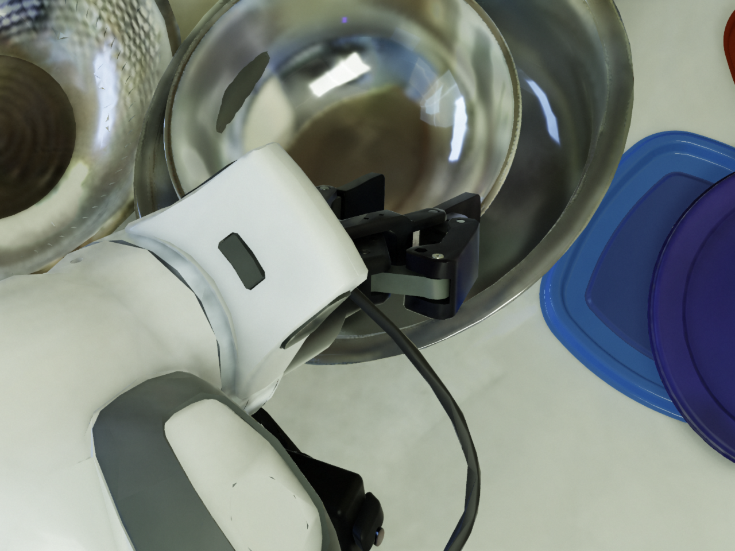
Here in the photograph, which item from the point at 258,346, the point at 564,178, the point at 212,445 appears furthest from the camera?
the point at 564,178

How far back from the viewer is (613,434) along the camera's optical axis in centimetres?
102.1

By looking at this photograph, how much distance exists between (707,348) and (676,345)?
1.9 cm

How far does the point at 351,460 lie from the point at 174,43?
10.12 inches

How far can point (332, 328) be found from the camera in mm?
742

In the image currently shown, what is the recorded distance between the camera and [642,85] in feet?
3.572

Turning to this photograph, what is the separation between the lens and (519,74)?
3.352 feet

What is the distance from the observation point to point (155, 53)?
3.402 ft

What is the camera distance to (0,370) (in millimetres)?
583

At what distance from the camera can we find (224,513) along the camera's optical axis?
58.7 cm

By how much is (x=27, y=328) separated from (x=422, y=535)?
1.475ft

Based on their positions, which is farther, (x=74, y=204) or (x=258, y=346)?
(x=74, y=204)

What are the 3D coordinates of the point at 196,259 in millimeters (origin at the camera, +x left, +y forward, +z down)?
(64, 669, -6)

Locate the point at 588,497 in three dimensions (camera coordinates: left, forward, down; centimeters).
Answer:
(-12.4, 101.0, 12.5)

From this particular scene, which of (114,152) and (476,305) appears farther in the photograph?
(114,152)

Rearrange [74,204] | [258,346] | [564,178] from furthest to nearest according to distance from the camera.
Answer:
[74,204] > [564,178] > [258,346]

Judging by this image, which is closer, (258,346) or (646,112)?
(258,346)

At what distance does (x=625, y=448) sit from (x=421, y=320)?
0.144 m

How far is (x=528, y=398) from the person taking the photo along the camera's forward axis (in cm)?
102.9

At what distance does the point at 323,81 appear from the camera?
41.21 inches

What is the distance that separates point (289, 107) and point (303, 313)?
1.324ft

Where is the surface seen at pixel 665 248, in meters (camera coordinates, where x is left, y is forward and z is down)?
(-0.169, 1.018, -0.015)

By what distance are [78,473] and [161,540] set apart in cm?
3.5
